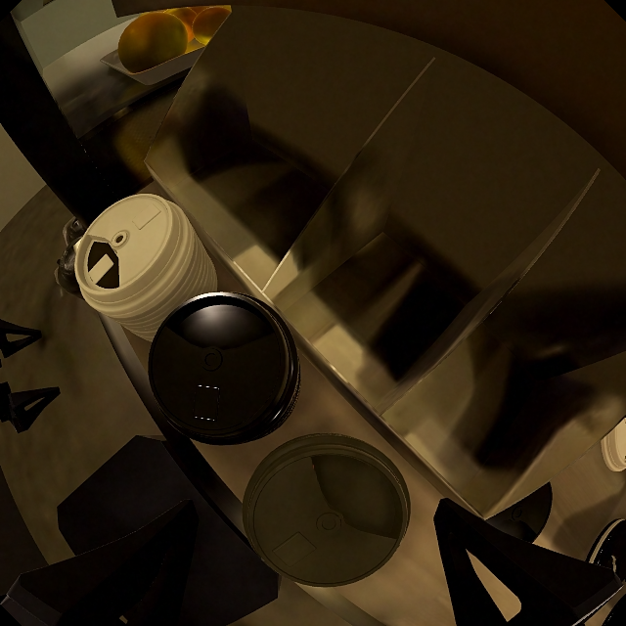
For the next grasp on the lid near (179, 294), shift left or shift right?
Horizontally, the lid near (179, 294) is offset from the gripper to the left.

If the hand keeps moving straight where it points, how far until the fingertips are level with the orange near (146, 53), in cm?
Projected onto the approach axis, the distance from the fingertips to the orange near (146, 53) comes to 16.1 cm.

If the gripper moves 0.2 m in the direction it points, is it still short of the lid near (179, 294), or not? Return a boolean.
False

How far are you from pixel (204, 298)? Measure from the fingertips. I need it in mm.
The gap between the jaw tips and pixel (204, 298) is about 130 mm.

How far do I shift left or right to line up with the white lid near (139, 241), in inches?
The TCP must translate sideways to align with the white lid near (139, 241), by 4.4 in to the left.

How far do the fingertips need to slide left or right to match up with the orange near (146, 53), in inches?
The horizontal offset in the image from the tool tip to the orange near (146, 53) is 6.8 in to the left.

